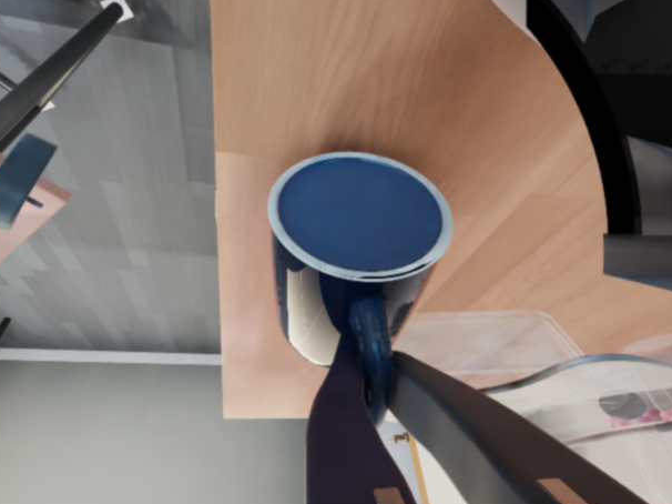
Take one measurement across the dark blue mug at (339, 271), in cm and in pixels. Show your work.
True size ~ 12.0 cm
Opposite edges: (307, 360), (382, 156)
Size in the image = sqrt((382 - 307)**2 + (360 - 156)**2) = 217 px
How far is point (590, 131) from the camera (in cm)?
1.3
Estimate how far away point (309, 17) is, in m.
0.128
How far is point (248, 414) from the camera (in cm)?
67.4
